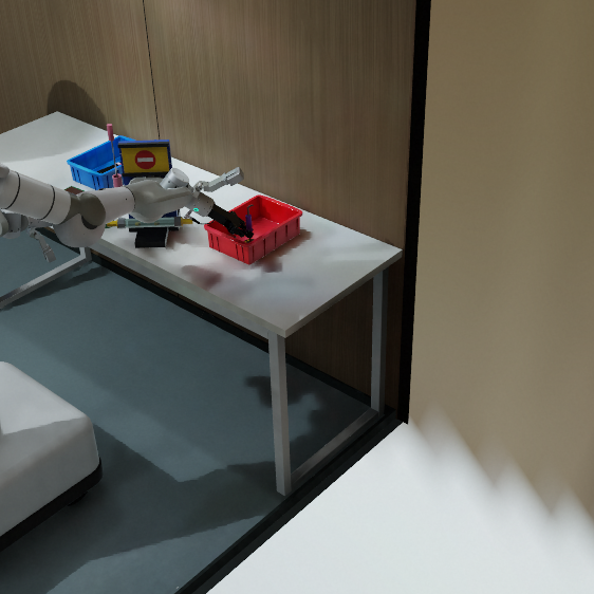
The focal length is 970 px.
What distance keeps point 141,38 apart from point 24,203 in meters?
1.120

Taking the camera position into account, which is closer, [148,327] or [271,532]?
[271,532]

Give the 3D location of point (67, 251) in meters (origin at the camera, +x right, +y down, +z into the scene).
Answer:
(-0.960, -0.192, 4.043)

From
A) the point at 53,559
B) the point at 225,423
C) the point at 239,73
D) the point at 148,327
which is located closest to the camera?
the point at 53,559

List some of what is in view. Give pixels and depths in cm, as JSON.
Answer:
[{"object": "sign", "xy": [134, 162], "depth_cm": 277.3}]

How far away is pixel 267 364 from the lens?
337.5 cm

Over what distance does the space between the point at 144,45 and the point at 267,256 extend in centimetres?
89.6

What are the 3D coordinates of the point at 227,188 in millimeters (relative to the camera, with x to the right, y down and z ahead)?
(-221, -346, 3103)

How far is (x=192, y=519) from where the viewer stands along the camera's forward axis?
2787mm

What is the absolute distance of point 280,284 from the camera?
8.643 feet

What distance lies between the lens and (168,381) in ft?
10.869

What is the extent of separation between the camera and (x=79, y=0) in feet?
10.707

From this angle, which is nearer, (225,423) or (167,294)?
(225,423)

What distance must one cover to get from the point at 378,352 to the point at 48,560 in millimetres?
1136

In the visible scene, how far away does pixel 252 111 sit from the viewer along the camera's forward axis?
9.631 feet

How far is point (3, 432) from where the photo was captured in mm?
2706

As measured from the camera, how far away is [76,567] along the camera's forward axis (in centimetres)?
265.4

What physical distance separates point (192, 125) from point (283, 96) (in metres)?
0.452
